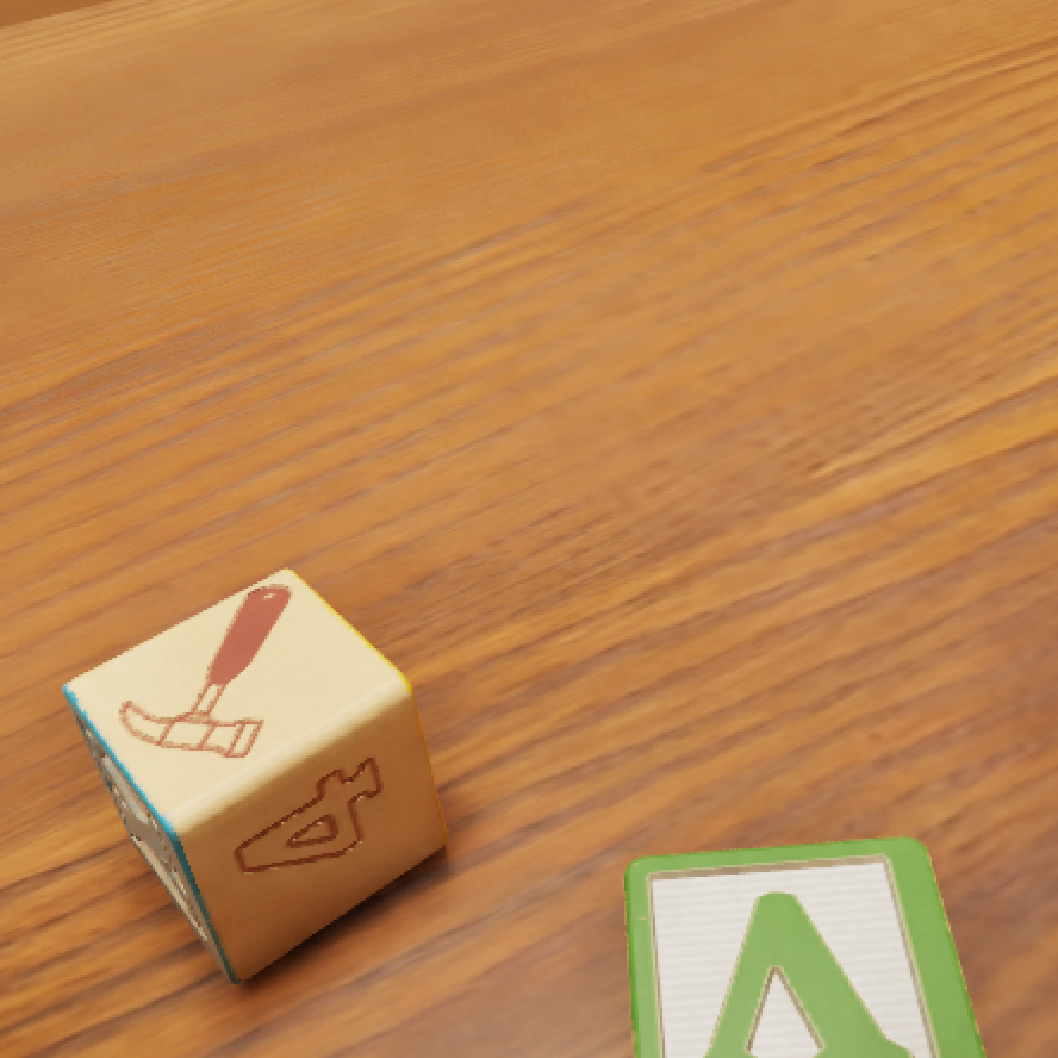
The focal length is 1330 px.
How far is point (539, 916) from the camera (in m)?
0.159
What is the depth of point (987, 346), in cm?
25.0
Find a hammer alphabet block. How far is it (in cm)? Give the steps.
Pixel: (289, 742)
Endpoints: (178, 624), (362, 900)
Apparent span = sqrt((362 - 178)**2 + (900 - 624)**2) = 332 px
Physical span ~ 3.9 cm
Distance from the camera = focal length * physical span / apparent span = 1330 * 3.9 / 332 = 15.6 cm
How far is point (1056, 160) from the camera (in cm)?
31.1
